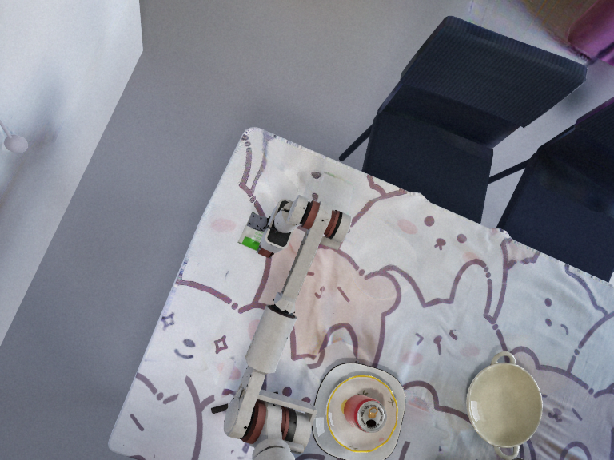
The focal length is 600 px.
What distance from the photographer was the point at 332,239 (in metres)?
0.959

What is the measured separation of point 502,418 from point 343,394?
1.209ft

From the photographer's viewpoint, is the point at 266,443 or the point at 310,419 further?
the point at 310,419

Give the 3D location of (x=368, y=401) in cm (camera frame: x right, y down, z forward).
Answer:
(11.7, 32.9, 115.5)

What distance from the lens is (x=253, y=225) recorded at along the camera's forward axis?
3.712 ft

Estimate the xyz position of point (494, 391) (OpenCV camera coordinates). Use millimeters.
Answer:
(410, 354, 1317)

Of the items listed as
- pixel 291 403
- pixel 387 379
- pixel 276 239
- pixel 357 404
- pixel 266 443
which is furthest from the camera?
pixel 387 379

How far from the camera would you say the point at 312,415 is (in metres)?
0.992

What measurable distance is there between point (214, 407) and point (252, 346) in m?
0.304

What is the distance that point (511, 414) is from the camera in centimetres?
131.5

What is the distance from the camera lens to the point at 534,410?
130.2cm

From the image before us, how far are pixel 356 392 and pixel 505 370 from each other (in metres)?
0.340

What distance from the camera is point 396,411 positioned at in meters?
1.212

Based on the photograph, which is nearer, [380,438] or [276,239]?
[276,239]

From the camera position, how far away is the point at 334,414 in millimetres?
1217

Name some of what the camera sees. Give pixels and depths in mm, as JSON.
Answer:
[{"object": "cream bowl", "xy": [500, 390], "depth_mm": 1320}, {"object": "red drink can", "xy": [356, 410], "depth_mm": 1151}]

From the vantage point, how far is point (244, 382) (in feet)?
3.156

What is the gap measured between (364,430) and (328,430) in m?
0.102
